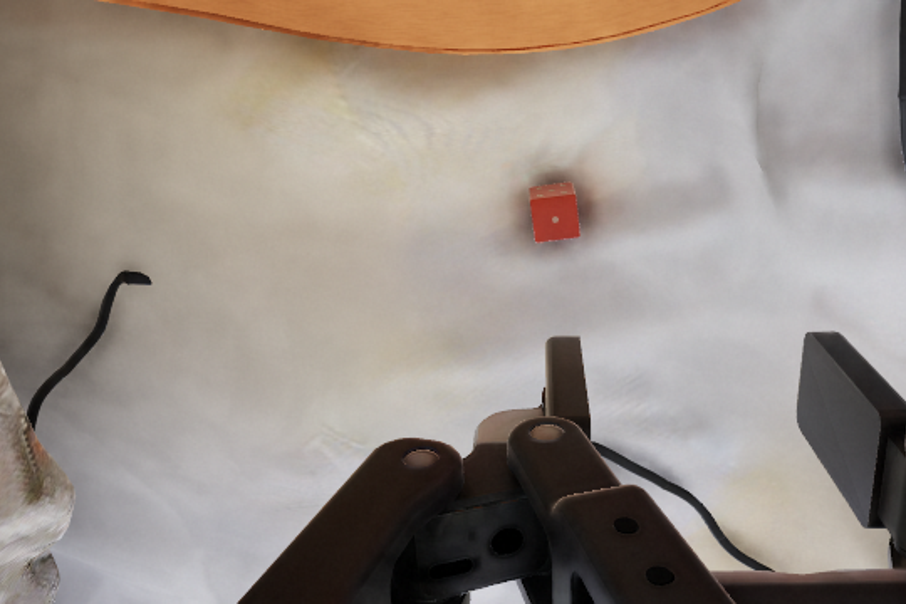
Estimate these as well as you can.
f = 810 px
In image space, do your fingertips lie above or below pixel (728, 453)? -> above
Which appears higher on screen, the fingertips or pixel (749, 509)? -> the fingertips
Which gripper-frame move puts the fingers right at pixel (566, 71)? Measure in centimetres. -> 2.3 left, then 5.3 up, then 9.5 forward
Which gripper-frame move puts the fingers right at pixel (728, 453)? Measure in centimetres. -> 5.3 right, then 11.5 down, then 15.7 forward
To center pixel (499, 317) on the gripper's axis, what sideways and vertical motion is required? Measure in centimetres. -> 4.6 left, then 4.1 down
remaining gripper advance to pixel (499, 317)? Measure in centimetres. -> 13.1
